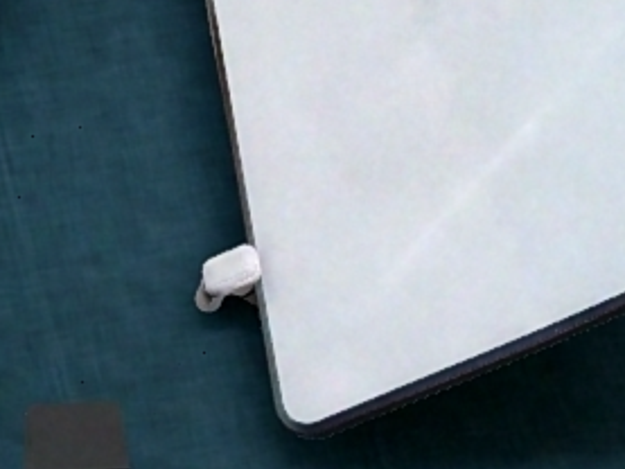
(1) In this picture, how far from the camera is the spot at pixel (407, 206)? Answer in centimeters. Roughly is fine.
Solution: 104
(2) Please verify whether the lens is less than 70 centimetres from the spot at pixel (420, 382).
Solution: no
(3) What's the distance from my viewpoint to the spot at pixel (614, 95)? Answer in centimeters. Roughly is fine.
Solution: 102
